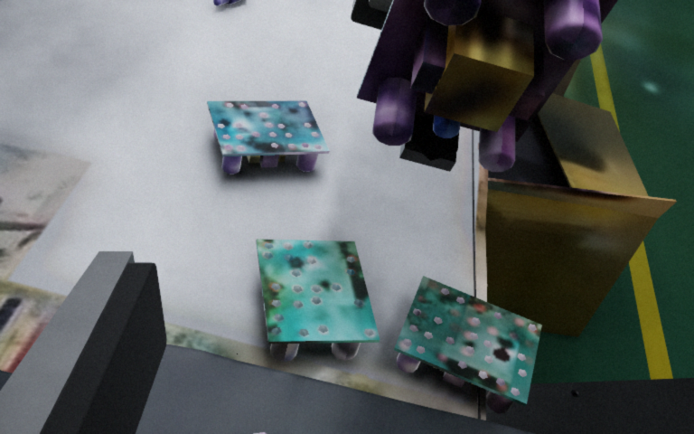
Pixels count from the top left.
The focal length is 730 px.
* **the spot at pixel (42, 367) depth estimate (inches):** 3
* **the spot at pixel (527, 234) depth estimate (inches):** 48
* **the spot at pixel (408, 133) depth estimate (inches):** 6
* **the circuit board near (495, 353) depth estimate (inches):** 11
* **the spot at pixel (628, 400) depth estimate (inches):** 32
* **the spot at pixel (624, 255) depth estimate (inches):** 49
